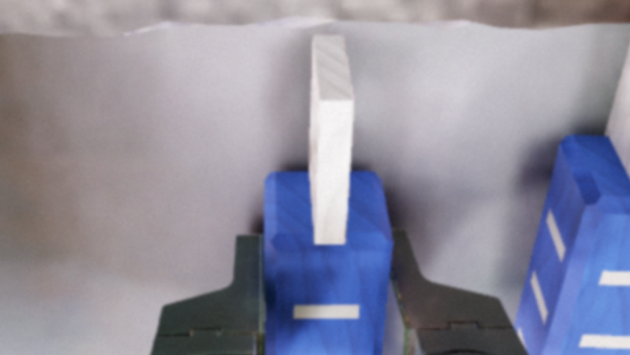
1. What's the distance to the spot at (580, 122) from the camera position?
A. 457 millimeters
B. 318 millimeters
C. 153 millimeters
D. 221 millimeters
C.
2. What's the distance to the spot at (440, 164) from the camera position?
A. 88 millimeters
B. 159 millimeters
B.
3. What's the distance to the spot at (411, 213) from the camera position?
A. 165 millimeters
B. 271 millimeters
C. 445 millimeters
A.
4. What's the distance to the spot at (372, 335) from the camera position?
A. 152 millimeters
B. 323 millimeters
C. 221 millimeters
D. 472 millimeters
A.
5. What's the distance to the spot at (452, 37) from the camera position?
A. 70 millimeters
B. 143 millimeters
B.
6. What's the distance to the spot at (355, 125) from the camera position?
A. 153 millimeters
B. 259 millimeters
A.
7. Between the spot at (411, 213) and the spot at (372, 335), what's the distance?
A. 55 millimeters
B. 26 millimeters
B.
